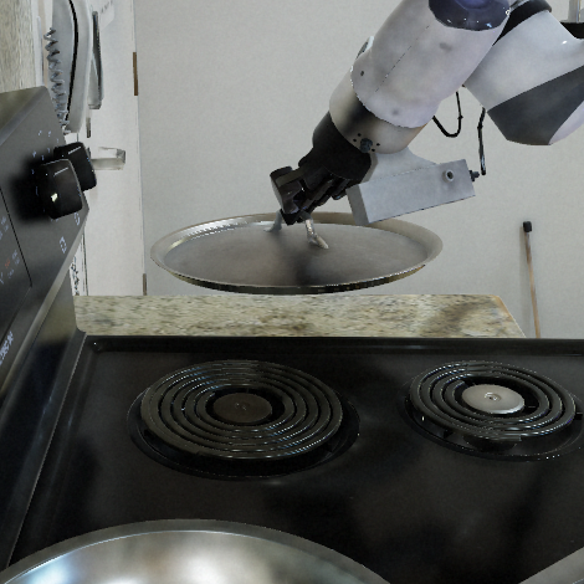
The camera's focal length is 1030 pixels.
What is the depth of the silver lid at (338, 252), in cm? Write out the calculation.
Real size ≈ 31.3 cm
Edge pixels: (150, 252), (441, 252)
Size in pixels = 441 − 150 = 291 px
Depth = focal length × real size / size in pixels = 1030 × 31.3 / 291 = 110.8 cm
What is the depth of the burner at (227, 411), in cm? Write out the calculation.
Real size ≈ 18.7 cm
Edge pixels: (140, 411), (341, 411)
Size in pixels = 341 − 140 = 201 px
Depth = focal length × real size / size in pixels = 1030 × 18.7 / 201 = 95.8 cm
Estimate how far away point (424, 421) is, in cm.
100.4
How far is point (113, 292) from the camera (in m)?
2.257
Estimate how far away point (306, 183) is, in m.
1.044
